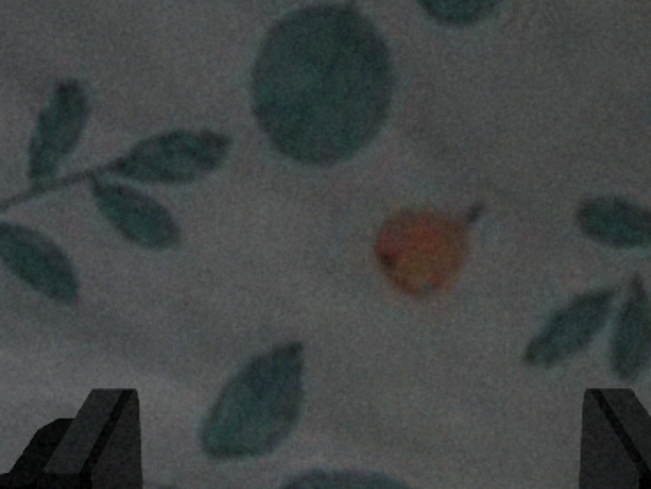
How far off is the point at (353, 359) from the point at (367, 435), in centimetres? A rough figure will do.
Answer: 2 cm
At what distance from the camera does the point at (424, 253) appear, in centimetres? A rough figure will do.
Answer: 28 cm
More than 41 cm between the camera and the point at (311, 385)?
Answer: no
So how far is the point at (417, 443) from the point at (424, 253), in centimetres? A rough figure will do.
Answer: 5 cm
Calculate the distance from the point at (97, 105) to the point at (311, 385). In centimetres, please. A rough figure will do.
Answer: 8 cm
